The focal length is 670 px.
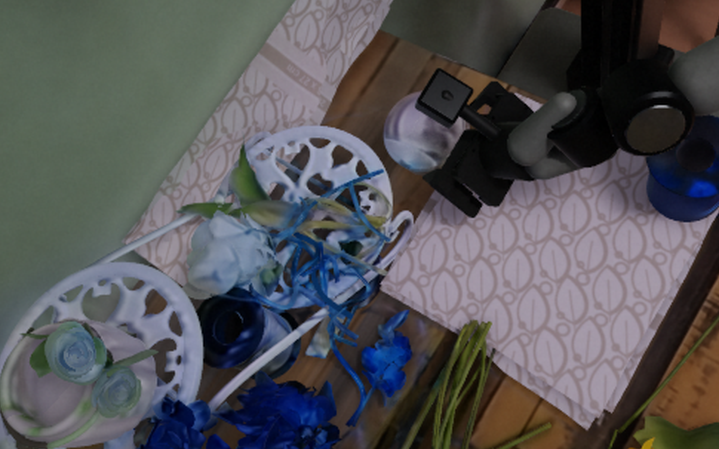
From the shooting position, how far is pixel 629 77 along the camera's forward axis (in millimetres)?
530

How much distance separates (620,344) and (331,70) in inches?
18.98

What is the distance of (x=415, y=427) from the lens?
654 mm

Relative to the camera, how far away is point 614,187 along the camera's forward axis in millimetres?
714

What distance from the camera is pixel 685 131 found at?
524 mm

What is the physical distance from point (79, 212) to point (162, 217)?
10.2 centimetres

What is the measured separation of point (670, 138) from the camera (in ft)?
1.722

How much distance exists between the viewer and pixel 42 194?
71.7 centimetres

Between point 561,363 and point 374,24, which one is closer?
point 561,363

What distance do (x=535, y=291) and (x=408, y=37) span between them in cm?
59.9

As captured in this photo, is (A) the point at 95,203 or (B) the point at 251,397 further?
(A) the point at 95,203

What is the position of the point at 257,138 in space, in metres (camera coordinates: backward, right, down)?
(-0.816, -0.124, -0.105)

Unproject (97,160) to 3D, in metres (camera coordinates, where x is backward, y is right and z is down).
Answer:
(-0.751, -0.288, -0.071)

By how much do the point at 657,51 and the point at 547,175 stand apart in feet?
2.395

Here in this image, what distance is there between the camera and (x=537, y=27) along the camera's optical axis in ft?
4.541

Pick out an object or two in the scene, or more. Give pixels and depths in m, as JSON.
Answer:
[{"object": "white pot", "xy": [85, 369], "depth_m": 0.505}, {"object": "pale blue flower", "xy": [214, 260], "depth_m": 0.696}, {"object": "white ornate metal plant stand", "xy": [154, 279], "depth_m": 0.658}]

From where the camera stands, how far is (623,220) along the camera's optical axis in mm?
700

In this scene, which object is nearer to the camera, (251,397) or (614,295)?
(251,397)
